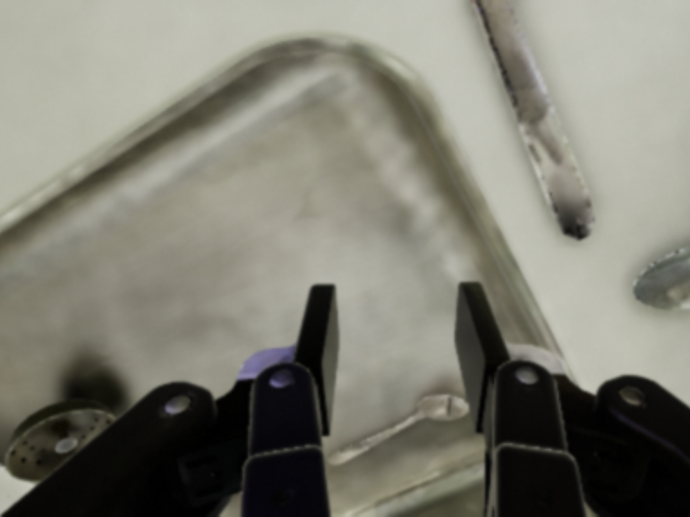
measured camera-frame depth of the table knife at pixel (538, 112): 6.6 inches
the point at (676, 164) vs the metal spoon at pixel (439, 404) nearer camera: The point at (676, 164)
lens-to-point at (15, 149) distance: 7.2 inches
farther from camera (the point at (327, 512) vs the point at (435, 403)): The point at (435, 403)
